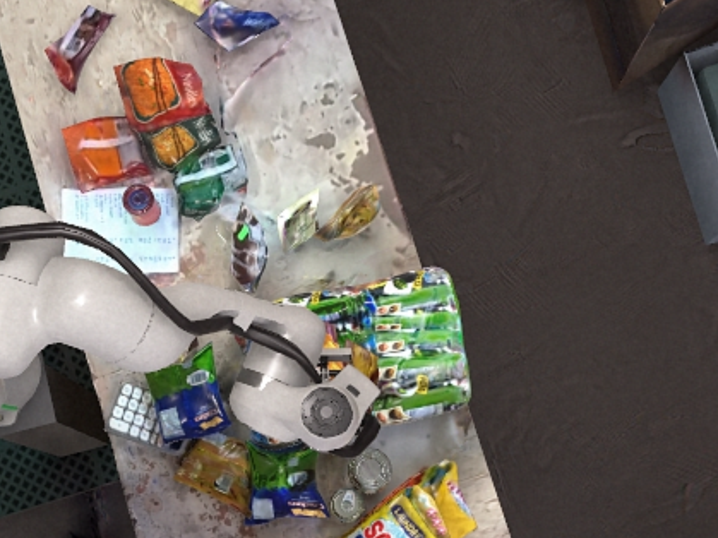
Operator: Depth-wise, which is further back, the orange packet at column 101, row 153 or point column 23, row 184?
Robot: I'd go with point column 23, row 184.
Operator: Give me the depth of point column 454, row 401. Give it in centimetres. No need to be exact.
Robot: It's 225 cm away.
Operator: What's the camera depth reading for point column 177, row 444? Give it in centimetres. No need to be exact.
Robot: 229 cm from the camera.
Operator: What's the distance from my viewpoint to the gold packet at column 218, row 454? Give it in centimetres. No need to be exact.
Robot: Approximately 226 cm.
